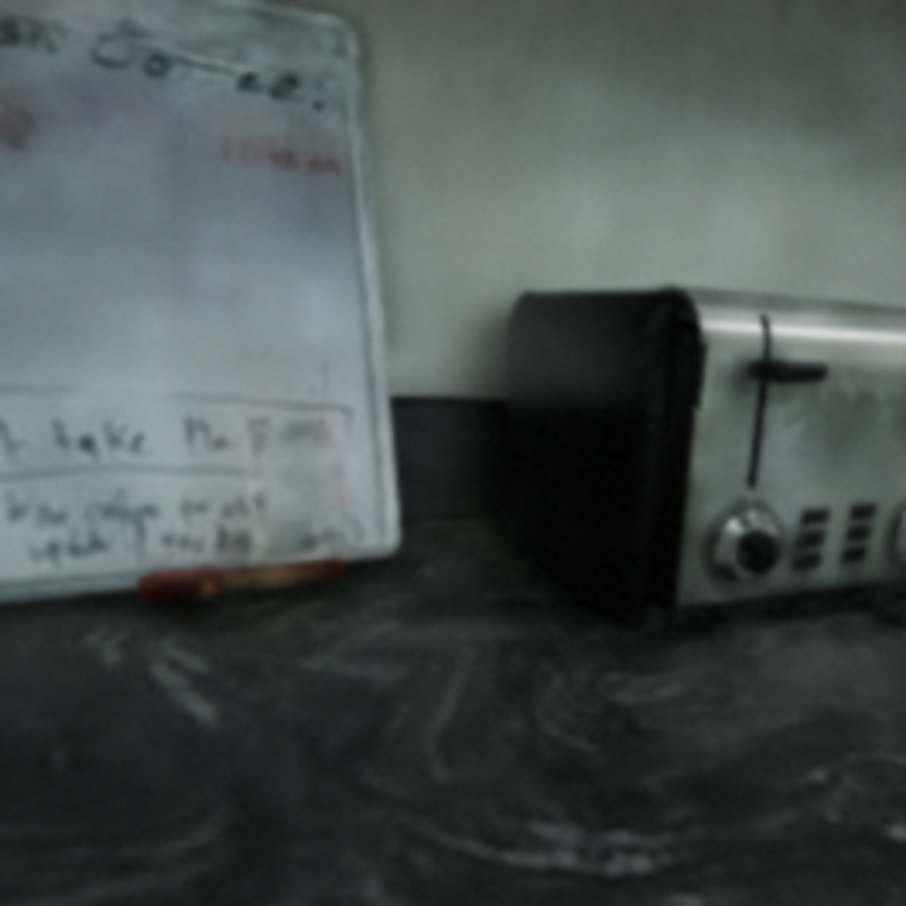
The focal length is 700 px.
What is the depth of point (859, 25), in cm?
63.5
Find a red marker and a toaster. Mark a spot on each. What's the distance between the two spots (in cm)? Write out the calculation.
Red marker: at (251, 582), depth ≈ 41.1 cm
Toaster: at (876, 435), depth ≈ 42.1 cm
Offset in the image plane ≈ 38.0 cm
Depth offset = 42.1 - 41.1 = 1.0 cm
Total distance = √(offset in the image plane² + depth offset²) = √(38.0² + 1.0²) = 38.0 cm
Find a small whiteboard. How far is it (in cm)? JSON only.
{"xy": [18, 299], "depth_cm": 38.1}
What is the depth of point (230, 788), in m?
0.249
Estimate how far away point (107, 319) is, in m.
0.398
